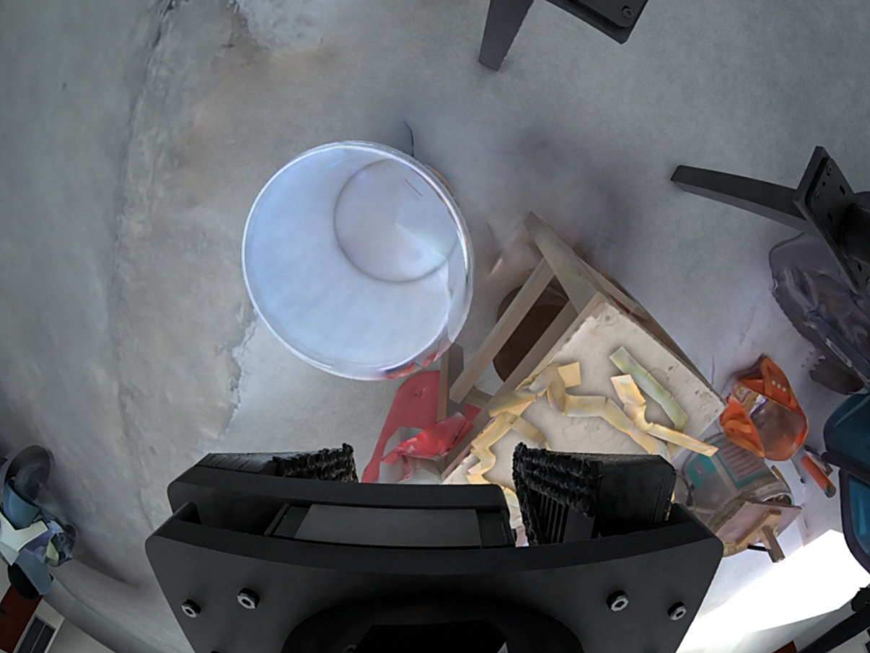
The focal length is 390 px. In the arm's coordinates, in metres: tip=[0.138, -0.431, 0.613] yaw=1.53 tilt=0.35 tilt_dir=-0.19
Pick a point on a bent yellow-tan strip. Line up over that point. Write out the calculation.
Bent yellow-tan strip: pixel (511, 399)
Spot straight below the gripper: (456, 209)
Gap right in the image ≈ 0.065 m
Gap up in the image ≈ -0.121 m
Image right, in the arm's axes = (cos(yaw), sin(yaw)) = (cos(1.53), sin(1.53)) = (0.041, 0.999)
Image up, in the arm's axes = (-sin(yaw), cos(yaw)) = (-0.999, 0.041)
Move = gap right × image right + gap up × image up = 0.065 × (0.041, 0.999) + (-0.121) × (-0.999, 0.041) = (0.124, 0.060) m
Goal = tip + move = (0.138, -0.431) + (0.124, 0.060) = (0.262, -0.371) m
Distance to move = √(0.124² + 0.060²) = 0.138 m
Lined up before the move (within 0.02 m)? 0.138 ≥ 0.02, so no
